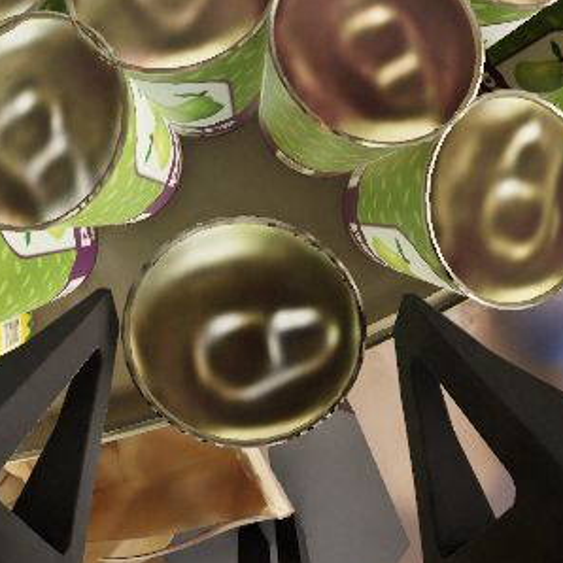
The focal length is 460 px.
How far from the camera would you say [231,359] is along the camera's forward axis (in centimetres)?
10.9

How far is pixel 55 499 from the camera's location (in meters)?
0.086

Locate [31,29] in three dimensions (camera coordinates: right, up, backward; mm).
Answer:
(-65, 61, -93)

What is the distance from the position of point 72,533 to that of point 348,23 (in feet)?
0.436

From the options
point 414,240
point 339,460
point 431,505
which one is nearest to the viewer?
point 431,505

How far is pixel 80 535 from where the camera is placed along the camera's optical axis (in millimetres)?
88

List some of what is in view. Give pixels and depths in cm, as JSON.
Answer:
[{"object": "green can", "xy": [8, 142], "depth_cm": 9.7}]

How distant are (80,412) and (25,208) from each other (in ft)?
0.164

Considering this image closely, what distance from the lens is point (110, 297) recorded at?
10.7 centimetres

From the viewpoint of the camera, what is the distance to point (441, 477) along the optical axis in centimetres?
9.4

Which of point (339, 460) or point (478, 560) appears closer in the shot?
point (478, 560)

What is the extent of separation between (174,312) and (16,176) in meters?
0.051

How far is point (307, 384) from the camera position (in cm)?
11.1

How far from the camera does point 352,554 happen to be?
1126 millimetres

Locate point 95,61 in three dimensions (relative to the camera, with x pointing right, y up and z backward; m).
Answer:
(-0.045, 0.051, -0.096)

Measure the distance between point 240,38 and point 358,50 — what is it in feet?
0.094

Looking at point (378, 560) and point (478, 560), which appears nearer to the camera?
point (478, 560)

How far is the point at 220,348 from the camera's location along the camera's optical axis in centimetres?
10.8
